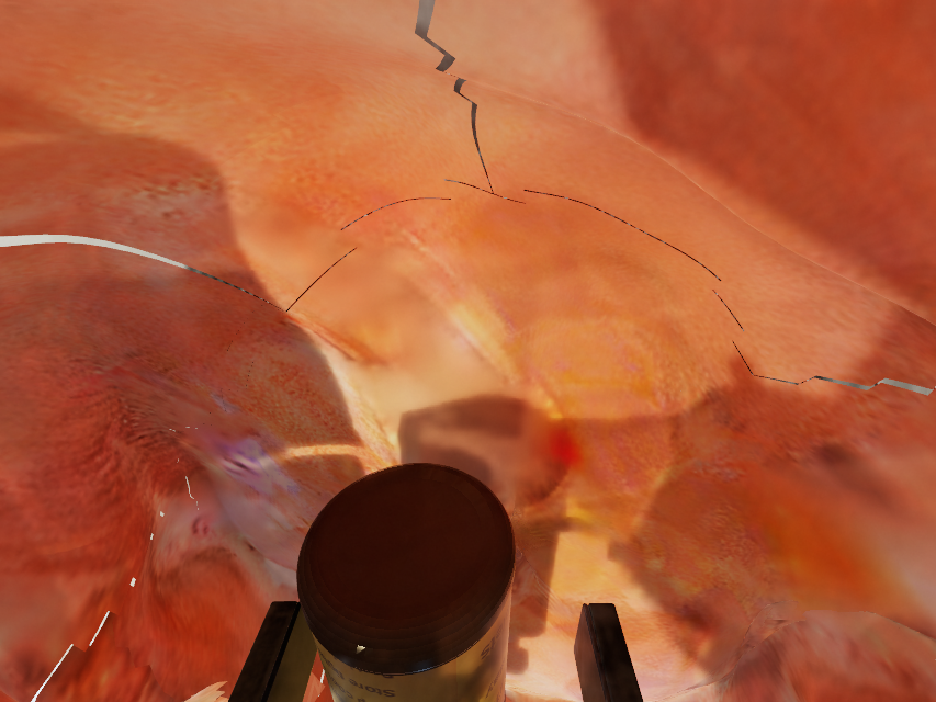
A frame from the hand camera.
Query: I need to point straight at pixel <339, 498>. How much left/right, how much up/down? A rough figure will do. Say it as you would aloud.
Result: left by three centimetres, up by three centimetres
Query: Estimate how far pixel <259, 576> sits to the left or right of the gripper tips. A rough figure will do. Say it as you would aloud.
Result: left by eight centimetres
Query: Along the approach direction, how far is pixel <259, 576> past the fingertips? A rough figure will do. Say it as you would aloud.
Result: four centimetres
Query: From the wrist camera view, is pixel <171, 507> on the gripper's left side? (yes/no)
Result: yes
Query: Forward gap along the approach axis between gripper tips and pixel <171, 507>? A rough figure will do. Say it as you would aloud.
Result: four centimetres
